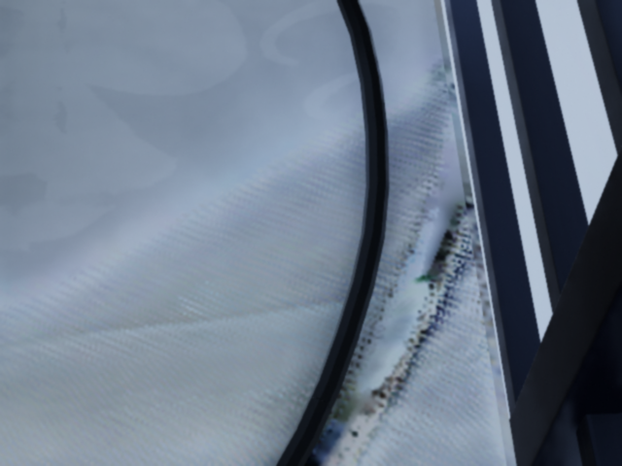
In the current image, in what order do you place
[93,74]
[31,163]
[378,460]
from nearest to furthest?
[378,460] → [31,163] → [93,74]

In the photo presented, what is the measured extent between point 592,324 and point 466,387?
300 mm

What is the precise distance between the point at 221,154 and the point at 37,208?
0.063 m

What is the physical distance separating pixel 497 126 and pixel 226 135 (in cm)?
73.5

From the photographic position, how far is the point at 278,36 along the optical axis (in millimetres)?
370

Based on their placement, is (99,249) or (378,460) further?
(99,249)

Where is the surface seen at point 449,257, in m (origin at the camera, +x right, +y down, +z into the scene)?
(0.044, 0.008, 0.313)

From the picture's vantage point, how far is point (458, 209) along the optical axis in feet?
1.063

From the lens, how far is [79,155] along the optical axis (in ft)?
1.098

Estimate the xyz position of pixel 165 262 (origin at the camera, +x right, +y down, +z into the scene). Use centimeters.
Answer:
(-4.6, 0.9, 31.0)

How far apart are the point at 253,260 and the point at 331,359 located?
0.050 m

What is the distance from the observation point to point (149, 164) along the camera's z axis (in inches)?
13.11

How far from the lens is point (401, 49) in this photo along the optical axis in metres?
0.367

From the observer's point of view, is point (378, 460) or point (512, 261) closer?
point (378, 460)

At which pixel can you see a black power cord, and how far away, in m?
(361, 41), 0.319 m

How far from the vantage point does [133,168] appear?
332 mm

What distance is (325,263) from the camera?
311 millimetres

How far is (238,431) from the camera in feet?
0.908
